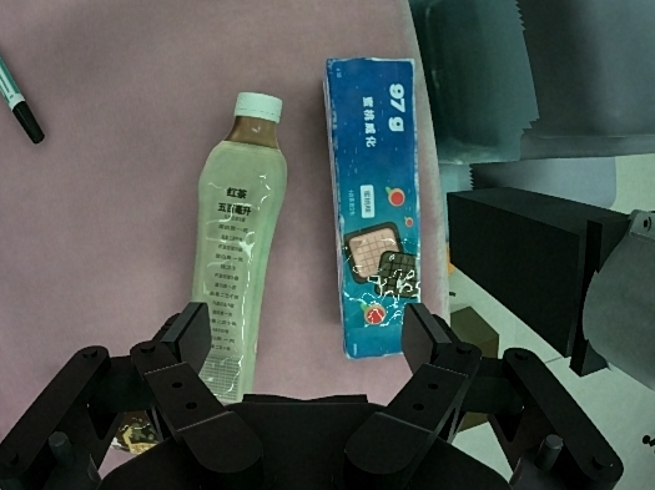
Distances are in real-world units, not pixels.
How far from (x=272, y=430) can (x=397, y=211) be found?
0.616 ft

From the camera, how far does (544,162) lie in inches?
26.37

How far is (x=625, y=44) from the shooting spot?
0.753ft

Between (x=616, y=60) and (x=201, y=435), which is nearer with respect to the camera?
(x=201, y=435)

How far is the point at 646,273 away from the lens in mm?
242

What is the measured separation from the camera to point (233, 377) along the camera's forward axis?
0.245 meters

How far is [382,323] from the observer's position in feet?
0.838

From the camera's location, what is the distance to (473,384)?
10.0cm

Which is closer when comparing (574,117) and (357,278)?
(357,278)

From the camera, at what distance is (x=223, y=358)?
0.241 m

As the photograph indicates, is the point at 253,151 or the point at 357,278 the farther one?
the point at 357,278

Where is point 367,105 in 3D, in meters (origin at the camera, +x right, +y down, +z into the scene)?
(0.026, -0.089, 0.221)

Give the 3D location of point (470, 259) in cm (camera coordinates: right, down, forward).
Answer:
(24.6, 2.4, 59.7)

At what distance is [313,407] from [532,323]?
1.402 ft

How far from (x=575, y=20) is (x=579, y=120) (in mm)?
98

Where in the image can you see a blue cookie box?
(364, 273)

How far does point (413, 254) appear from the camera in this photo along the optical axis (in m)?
0.247

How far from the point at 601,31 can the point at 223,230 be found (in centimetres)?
36.6
